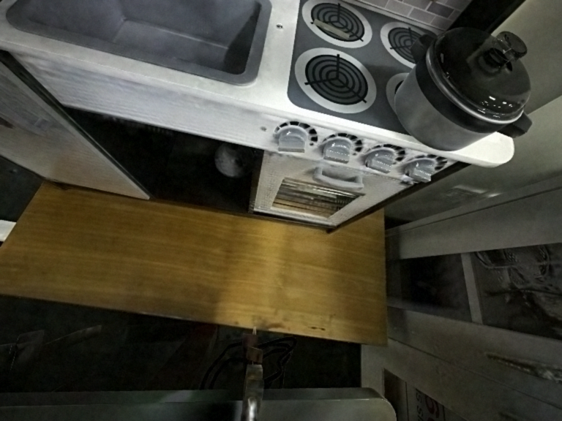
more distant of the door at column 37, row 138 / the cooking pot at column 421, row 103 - The door.
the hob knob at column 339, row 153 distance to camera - 29 centimeters.
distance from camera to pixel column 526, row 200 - 48 centimeters.
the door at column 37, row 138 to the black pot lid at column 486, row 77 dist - 66 centimeters.
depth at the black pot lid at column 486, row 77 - 20 centimeters.
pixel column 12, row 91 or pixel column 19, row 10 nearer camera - Pixel column 19, row 10.
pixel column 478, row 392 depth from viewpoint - 50 centimeters.
